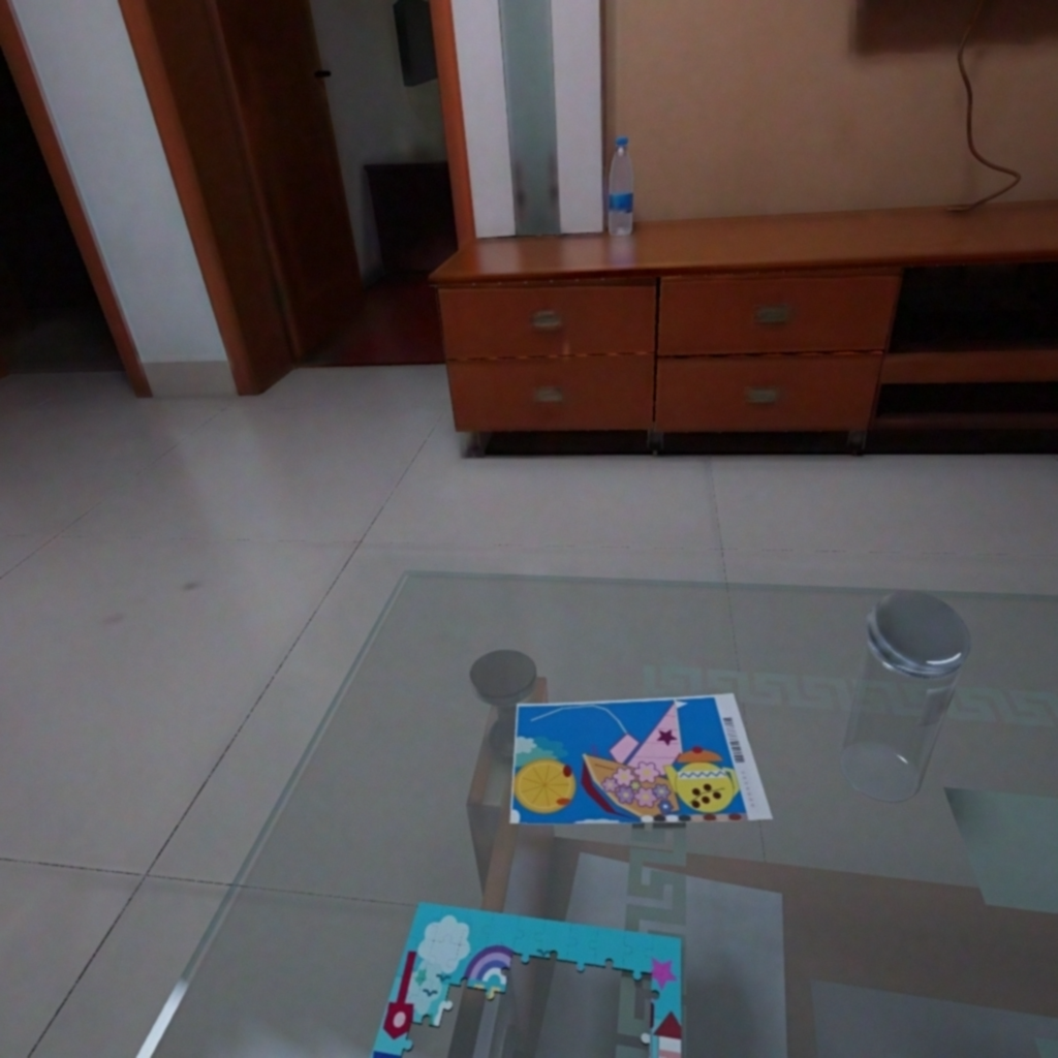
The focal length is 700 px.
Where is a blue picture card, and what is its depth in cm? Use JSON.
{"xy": [604, 760], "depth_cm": 49.3}
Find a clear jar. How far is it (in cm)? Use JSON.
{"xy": [890, 702], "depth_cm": 40.7}
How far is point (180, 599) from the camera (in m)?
1.449
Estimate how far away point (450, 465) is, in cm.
188.1
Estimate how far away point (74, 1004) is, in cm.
79.0
